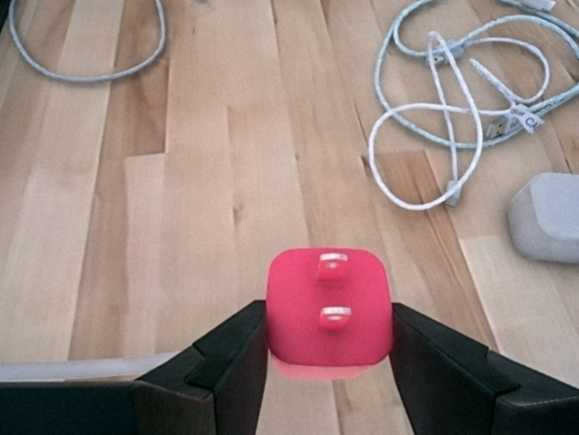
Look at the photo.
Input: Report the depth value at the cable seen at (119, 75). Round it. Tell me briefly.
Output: 30 centimetres, roughly.
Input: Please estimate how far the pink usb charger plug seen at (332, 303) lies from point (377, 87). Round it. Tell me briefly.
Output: Around 24 centimetres.
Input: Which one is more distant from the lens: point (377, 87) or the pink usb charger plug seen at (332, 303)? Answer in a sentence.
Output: Point (377, 87) is the farther one.
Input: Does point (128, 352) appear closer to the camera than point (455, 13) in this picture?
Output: Yes
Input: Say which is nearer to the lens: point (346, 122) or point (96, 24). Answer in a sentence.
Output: It's point (346, 122).
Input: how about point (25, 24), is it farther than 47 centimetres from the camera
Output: No
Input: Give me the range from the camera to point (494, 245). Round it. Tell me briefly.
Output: Roughly 23 centimetres.
